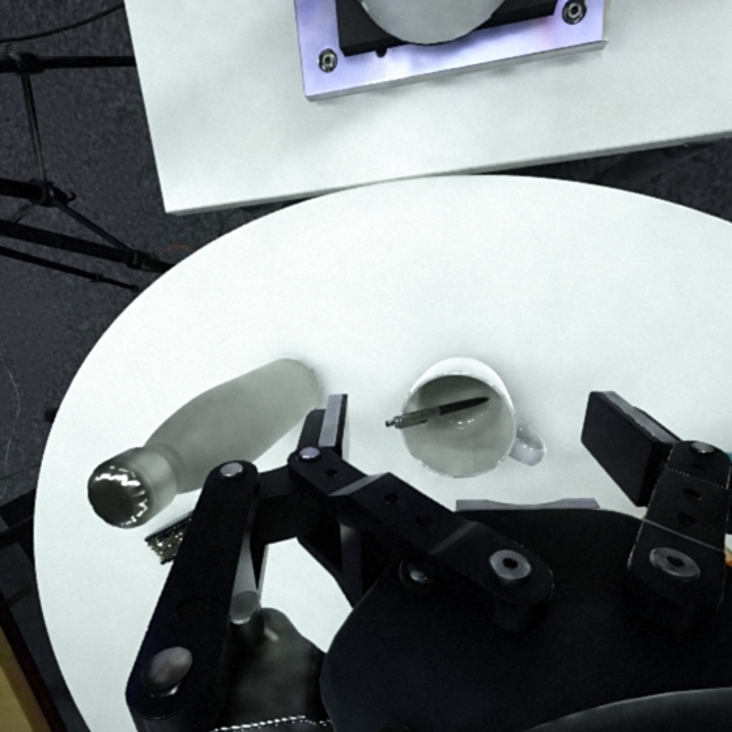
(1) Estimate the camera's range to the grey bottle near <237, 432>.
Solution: 314 millimeters
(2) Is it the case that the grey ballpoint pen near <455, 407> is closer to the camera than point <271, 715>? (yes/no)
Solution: No
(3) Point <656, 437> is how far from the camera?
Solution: 119 millimeters
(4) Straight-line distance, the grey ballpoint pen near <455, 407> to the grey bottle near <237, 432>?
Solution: 186 millimeters
